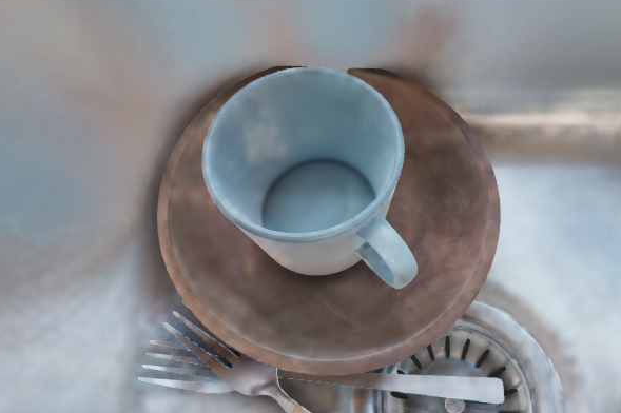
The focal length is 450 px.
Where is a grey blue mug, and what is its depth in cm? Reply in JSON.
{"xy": [304, 190], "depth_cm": 28.0}
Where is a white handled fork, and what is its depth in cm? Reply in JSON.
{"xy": [256, 379], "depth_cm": 23.4}
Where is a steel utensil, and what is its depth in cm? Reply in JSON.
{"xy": [439, 386], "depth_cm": 24.7}
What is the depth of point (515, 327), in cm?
25.6
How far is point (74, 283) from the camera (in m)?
0.195
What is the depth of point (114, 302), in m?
0.220
